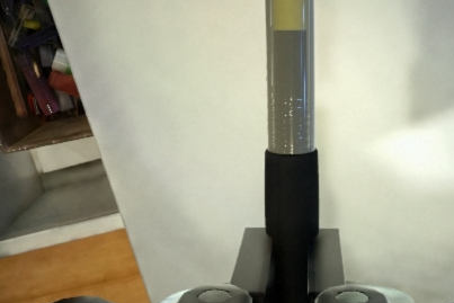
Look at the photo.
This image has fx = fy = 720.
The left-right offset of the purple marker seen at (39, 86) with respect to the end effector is 197 millimetres left.
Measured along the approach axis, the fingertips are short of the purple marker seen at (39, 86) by 380 millimetres.
